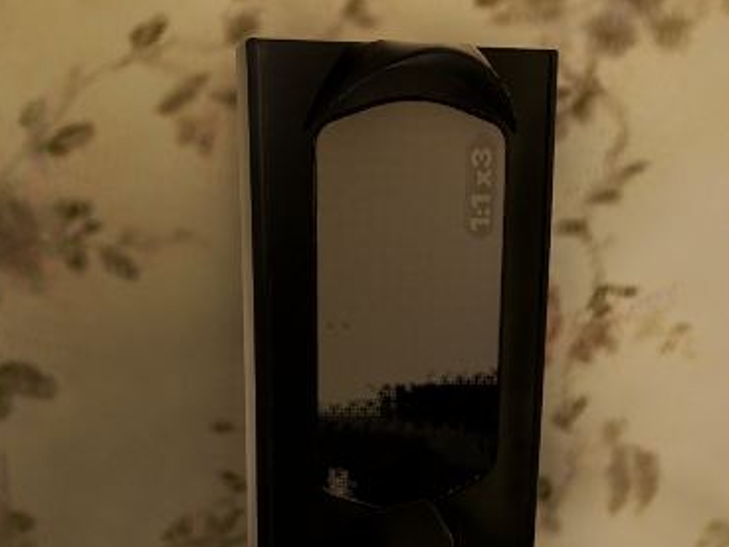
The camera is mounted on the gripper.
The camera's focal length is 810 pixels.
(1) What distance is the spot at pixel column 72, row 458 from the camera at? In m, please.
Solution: 0.196
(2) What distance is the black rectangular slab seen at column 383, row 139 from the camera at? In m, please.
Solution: 0.143
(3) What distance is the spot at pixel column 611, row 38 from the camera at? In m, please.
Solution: 0.202
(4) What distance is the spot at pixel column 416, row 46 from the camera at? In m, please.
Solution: 0.130
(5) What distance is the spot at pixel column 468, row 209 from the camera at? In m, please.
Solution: 0.149
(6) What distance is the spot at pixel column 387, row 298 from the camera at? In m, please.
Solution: 0.148
